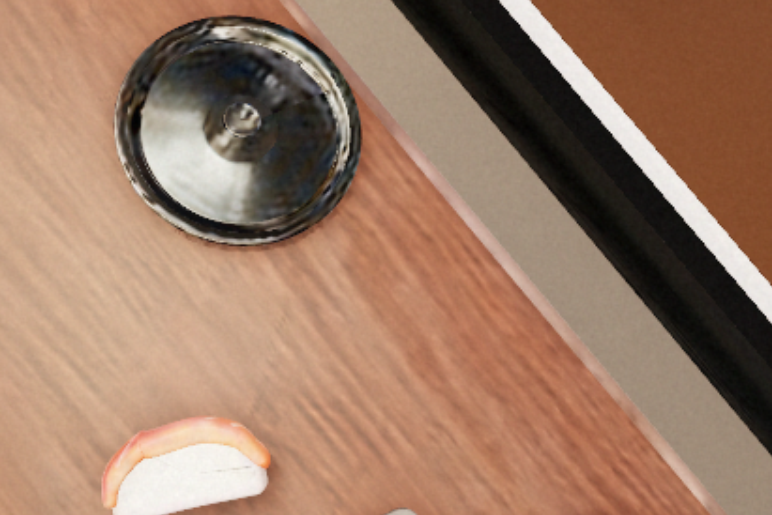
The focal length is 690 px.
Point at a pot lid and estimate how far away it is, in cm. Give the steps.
Position in the image: (207, 111)
Edge pixels: (126, 75), (349, 186)
Span in the image = √((349 - 126)² + (186 - 75)²) = 249 px
Real span ≈ 9.8 cm
Distance from the camera = focal length · real span / span in the image = 690 · 9.8 / 249 = 27.2 cm
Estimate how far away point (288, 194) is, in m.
0.281
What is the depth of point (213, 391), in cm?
26.4
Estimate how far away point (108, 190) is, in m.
0.270
